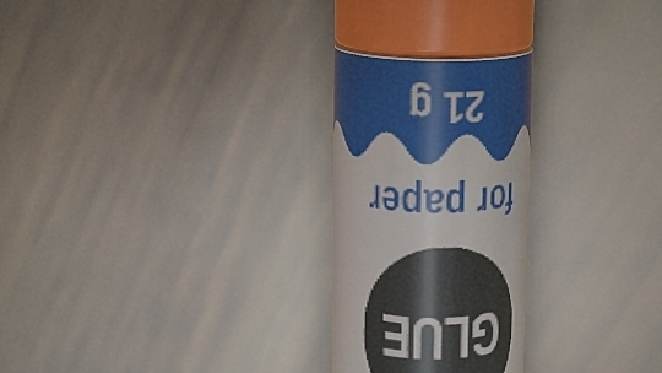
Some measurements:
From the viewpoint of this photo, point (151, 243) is 23.4 cm away.
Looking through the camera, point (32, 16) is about 22.7 cm away.
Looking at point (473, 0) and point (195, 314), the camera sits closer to point (473, 0).
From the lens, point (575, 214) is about 22.7 cm away.
